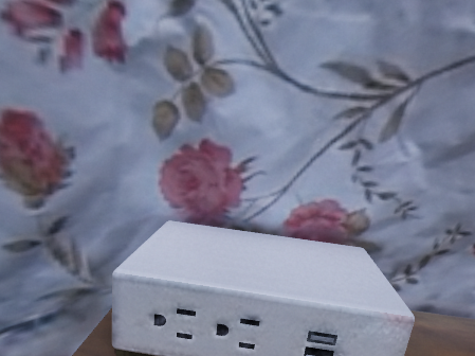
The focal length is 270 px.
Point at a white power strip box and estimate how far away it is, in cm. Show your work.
Location: (275, 317)
Edges: (112, 281), (412, 329)
Apparent size = sqrt((412 - 112)^2 + (329 - 281)^2) = 304 px
Real size ≈ 13.7 cm
Distance from the camera = focal length * real size / apparent size = 270 * 13.7 / 304 = 12.2 cm
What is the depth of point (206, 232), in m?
0.179
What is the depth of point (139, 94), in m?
0.167
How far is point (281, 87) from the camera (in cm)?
16.6
